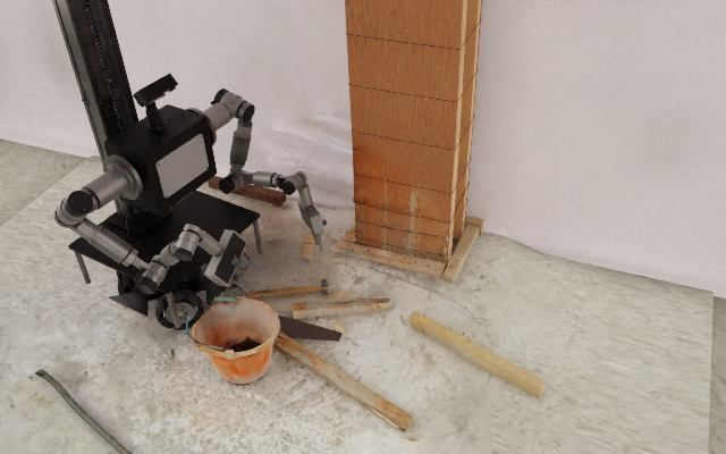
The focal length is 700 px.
- Distance between the long brown batten @ (370, 401) and the yellow batten @ (475, 354) please
- Approximately 0.41 metres
- Distance between the brown formwork column @ (420, 95) and the surface at (168, 286) please
- Approximately 1.08 metres
- Distance between the orange plastic bucket @ (243, 371) and the wooden handled hammer @ (248, 295) please
- Approximately 0.45 metres
- Distance between the surface at (95, 182) and the surface at (470, 126) please
- Approximately 1.36 metres
- Distance between the stained wooden batten @ (304, 308) and the surface at (514, 10) please
- Approximately 1.32 metres
- Distance between the surface at (251, 295) and the surface at (338, 125) please
- Approximately 0.86 metres
- Which of these is closer to the viewer: the surface at (251, 295) or the long brown batten @ (370, 401)?
- The long brown batten @ (370, 401)
- Please tell me the depth of the wooden handled hammer @ (248, 295) as seen from the camera.
- Approximately 2.75 metres
